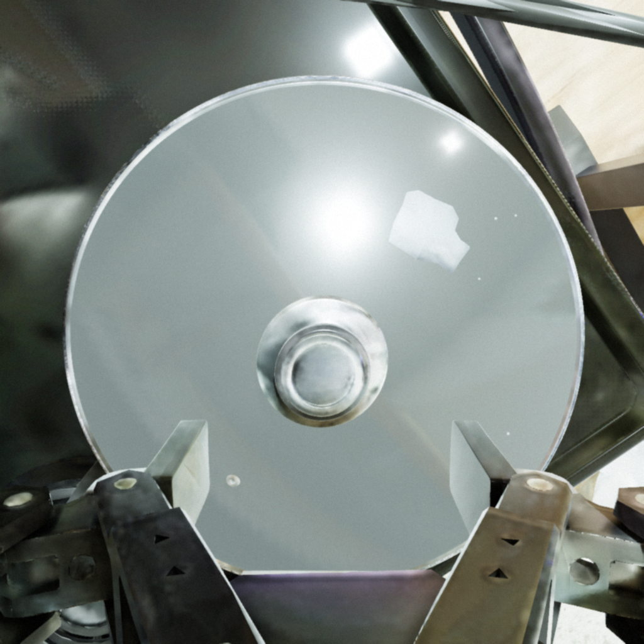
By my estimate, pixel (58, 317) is 35 centimetres from the camera.
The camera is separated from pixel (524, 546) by 8 centimetres.
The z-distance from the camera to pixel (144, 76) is 32 centimetres.
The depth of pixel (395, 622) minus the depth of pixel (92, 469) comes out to -22 centimetres.
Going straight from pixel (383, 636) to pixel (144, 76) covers 34 centimetres.
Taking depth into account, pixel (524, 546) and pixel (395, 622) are 2 centimetres apart.
